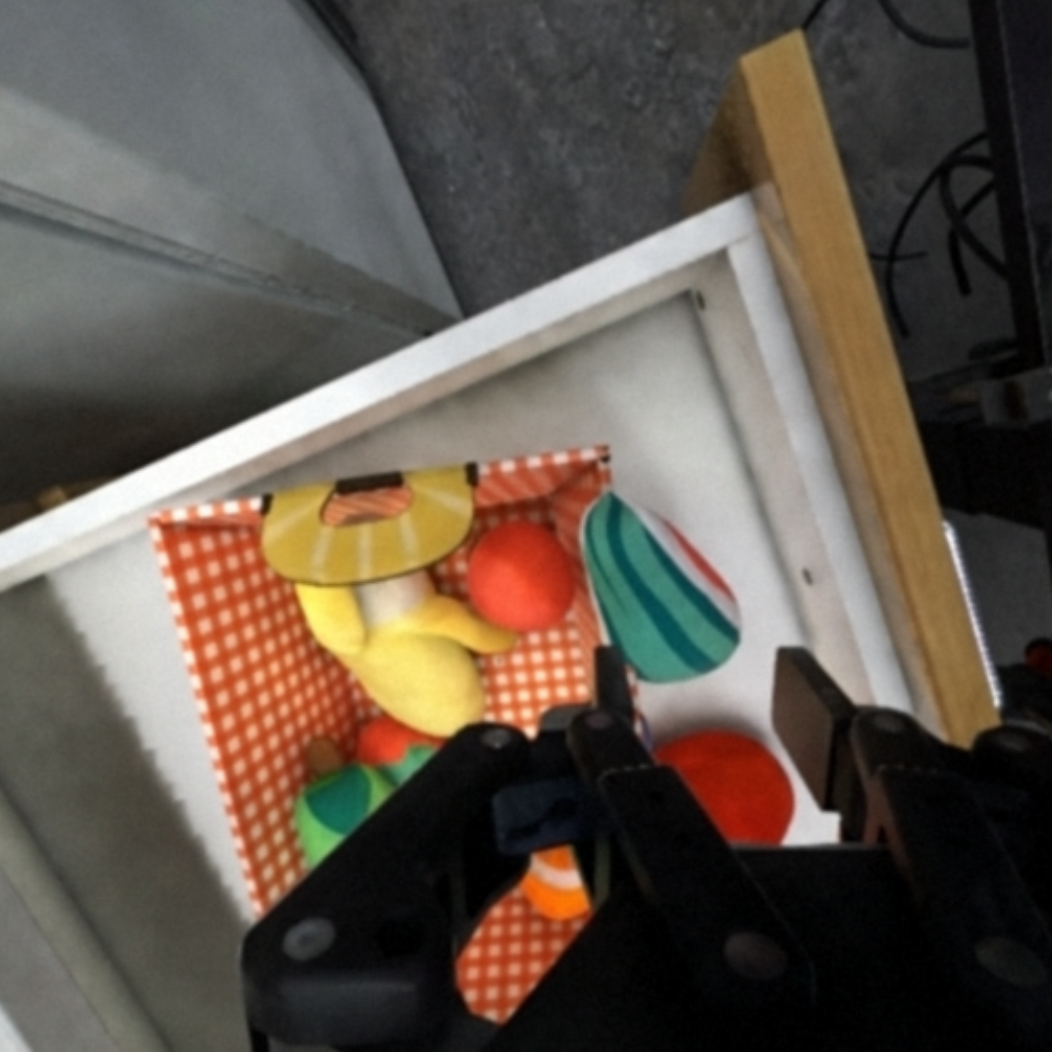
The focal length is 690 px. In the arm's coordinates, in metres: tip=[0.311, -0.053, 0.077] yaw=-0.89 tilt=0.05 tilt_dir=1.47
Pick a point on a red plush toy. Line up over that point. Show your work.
Red plush toy: pixel (523, 553)
Going straight down, the gripper lands at: (665, 598)
Gap right in the picture ≈ -0.056 m
Gap up in the picture ≈ 0.002 m
Picture right, in the arm's axes = (cos(yaw), sin(yaw)) = (cos(-0.89), sin(-0.89)) = (0.629, -0.777)
Picture up, in the arm's axes = (-sin(yaw), cos(yaw)) = (0.777, 0.629)
Move = gap right * picture right + gap up * picture up = -0.056 * (0.629, -0.777) + 0.002 * (0.777, 0.629) = (-0.034, 0.045) m
New position = tip + move = (0.311, -0.053) + (-0.034, 0.045) = (0.277, -0.008) m
Length of the move = sqrt((-0.034)^2 + 0.045^2) = 0.056 m
Lined up already (within 0.02 m)? 0.056 >= 0.02, so no
